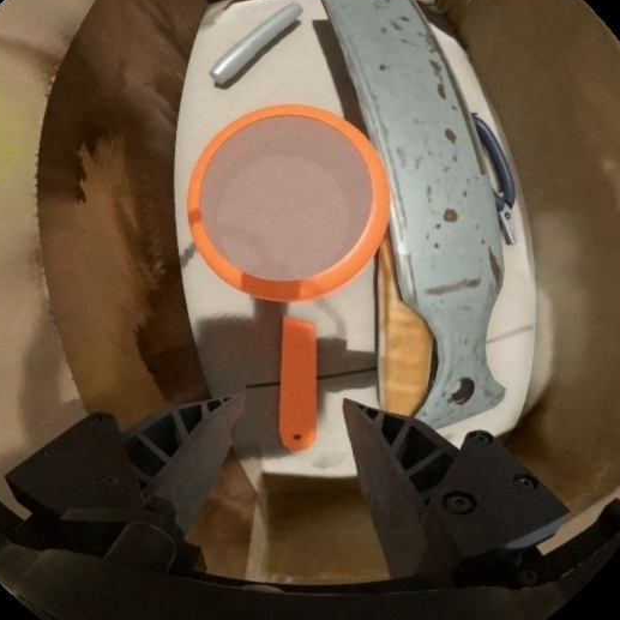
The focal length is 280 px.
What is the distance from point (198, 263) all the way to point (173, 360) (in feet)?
0.244

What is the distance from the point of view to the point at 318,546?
15.7 cm

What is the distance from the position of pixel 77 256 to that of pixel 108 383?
63mm

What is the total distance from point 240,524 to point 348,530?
0.264ft

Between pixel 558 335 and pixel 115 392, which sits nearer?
pixel 115 392

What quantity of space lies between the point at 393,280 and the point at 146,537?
0.184 meters

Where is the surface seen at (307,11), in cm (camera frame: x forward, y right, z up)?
(17.4, 0.4, 30.3)

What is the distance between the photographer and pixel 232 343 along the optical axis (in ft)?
0.672

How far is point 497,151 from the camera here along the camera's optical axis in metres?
0.179

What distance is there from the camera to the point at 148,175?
0.518 ft

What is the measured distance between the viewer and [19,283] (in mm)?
57

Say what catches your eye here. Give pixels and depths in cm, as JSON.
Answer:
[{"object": "light grey tube", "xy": [240, 52], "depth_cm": 15.8}, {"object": "grey flat utensil", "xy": [434, 121], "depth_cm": 15.4}, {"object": "orange strainer", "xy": [269, 217], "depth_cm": 14.4}]

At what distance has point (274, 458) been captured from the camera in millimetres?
214

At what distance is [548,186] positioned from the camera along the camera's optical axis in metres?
0.162

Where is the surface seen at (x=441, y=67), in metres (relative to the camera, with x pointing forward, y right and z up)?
(0.146, 0.107, 0.184)

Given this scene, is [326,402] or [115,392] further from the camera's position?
[326,402]

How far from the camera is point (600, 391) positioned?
12.8 centimetres

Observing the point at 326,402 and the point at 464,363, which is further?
the point at 326,402
